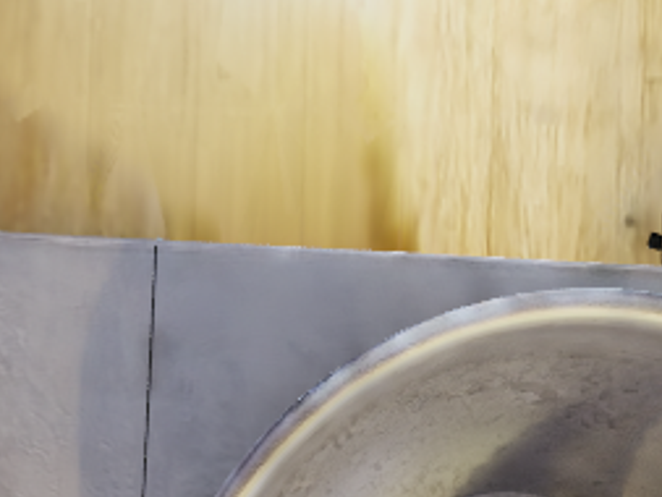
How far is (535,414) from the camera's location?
34.1cm

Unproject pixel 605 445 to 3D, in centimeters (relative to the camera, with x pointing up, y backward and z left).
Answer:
(-5.4, -34.6, -7.4)

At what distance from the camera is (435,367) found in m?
0.312

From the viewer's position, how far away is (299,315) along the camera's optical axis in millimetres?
349

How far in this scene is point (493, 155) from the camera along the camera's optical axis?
3.703 ft

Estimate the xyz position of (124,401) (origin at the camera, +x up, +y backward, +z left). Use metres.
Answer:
(-0.042, -0.343, 0.057)

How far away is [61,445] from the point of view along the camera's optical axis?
1.117 feet

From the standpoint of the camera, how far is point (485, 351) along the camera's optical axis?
0.312 m

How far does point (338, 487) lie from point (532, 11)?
86.6 centimetres

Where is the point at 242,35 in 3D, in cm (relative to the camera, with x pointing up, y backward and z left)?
(18.9, -110.3, 7.9)

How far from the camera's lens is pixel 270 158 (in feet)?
3.625

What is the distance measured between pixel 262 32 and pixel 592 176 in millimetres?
322

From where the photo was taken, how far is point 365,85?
1116 millimetres

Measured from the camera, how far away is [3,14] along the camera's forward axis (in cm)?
107.8
